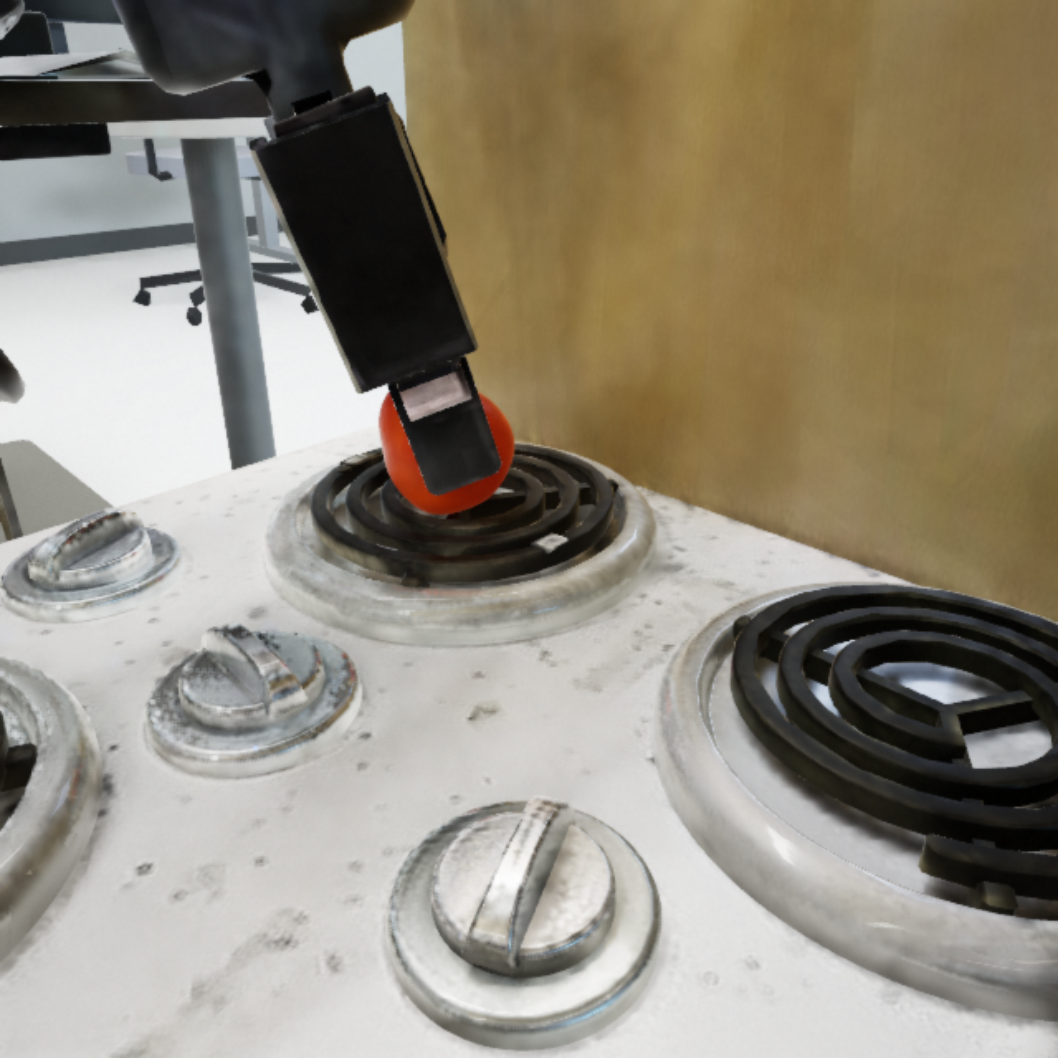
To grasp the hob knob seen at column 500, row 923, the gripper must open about 3.4 cm.
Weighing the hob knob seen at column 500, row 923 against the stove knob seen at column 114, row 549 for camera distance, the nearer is the hob knob.
